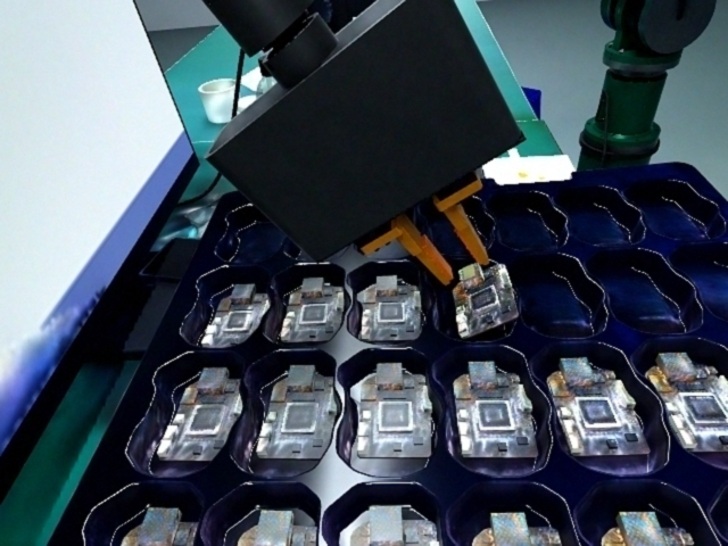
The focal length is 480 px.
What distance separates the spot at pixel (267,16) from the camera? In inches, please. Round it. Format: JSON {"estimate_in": 8}
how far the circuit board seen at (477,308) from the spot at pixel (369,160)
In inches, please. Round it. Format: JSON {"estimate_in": 5}
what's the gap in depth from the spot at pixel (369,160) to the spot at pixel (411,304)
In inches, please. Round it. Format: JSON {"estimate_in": 3}
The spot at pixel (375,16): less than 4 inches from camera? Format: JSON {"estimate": false}
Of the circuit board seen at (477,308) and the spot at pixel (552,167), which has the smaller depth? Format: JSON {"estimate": "circuit board seen at (477,308)"}
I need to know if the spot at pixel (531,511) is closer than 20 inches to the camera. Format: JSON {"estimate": true}
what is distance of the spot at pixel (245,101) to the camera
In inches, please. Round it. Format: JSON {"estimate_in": 36}
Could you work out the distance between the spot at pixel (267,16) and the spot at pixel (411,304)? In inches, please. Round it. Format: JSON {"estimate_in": 8}
